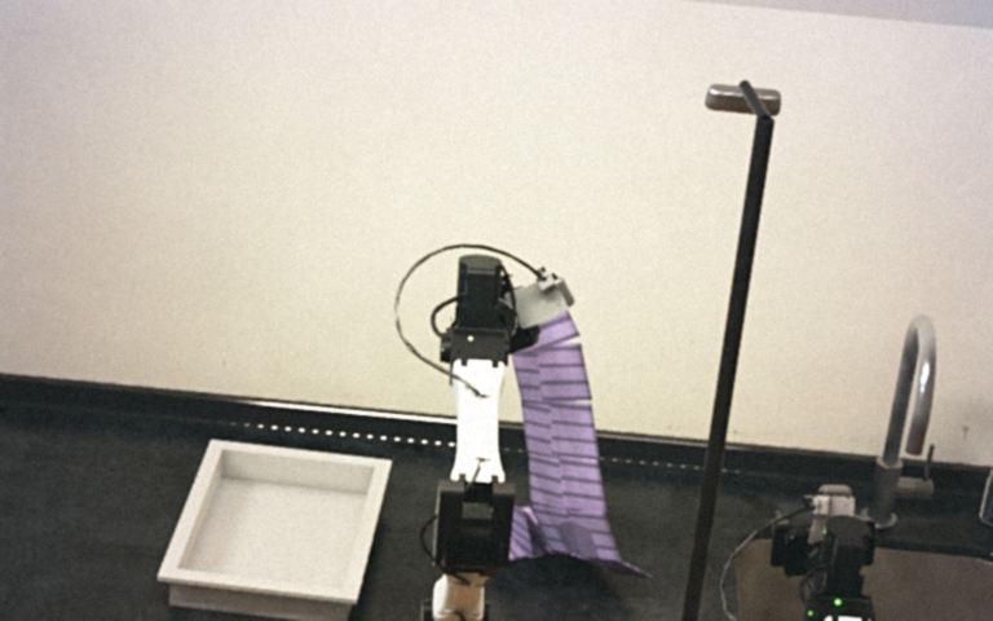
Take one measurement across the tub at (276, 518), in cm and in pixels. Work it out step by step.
True span: about 28.0 cm
Opposite edges: (180, 521), (371, 543)
Apparent span = sqrt((371 - 180)^2 + (543 - 521)^2) = 192 px
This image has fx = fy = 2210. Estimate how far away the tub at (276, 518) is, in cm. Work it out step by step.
Depth = focal length * true span / apparent span = 2210 * 28.0 / 192 = 322.3 cm
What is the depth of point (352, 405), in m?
3.556
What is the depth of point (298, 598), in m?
3.098
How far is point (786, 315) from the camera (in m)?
3.439
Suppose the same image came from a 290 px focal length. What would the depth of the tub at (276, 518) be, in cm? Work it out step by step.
Depth = focal length * true span / apparent span = 290 * 28.0 / 192 = 42.3 cm
